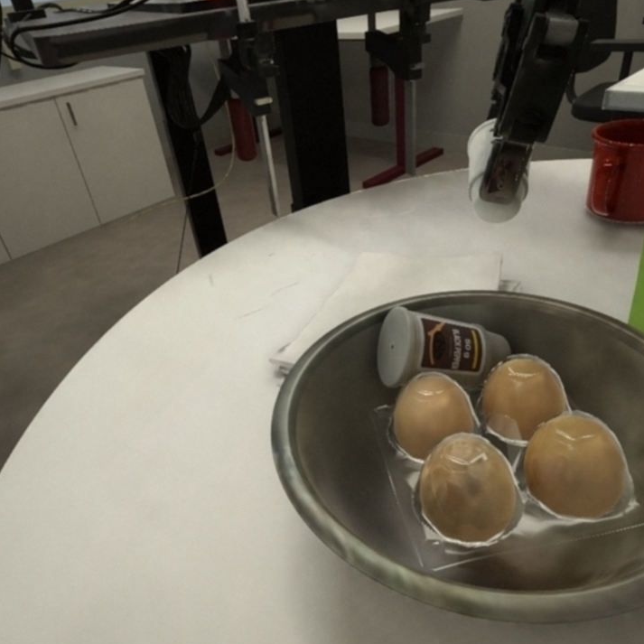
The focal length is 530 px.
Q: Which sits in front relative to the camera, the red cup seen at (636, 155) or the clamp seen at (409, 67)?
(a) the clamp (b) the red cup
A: b
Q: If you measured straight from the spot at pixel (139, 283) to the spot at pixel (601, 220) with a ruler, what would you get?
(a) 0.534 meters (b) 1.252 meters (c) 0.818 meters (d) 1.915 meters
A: d
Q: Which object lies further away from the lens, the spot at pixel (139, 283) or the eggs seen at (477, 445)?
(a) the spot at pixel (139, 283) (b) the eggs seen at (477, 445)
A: a
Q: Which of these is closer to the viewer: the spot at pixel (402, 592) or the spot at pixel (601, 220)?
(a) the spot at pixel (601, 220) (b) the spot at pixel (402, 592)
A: b
